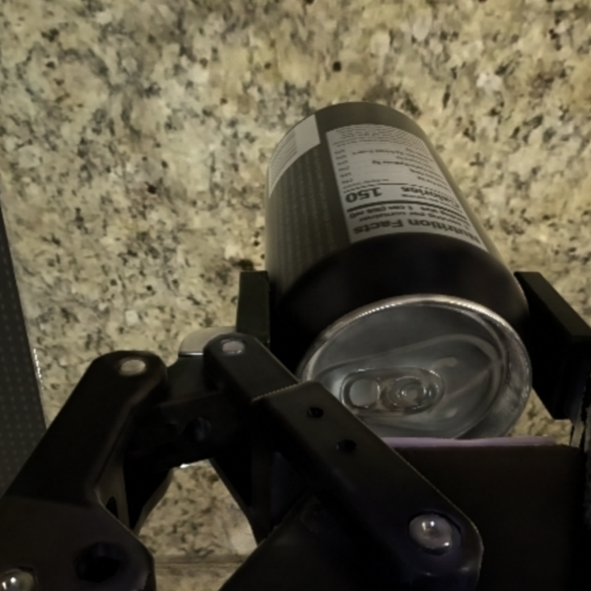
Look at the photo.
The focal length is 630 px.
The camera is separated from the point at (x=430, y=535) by 76 mm.
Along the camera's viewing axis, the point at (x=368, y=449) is 90 mm out.
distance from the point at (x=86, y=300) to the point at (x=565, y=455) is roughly 317 mm
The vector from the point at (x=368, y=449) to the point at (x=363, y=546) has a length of 14 mm.
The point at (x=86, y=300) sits 370 mm from the camera.
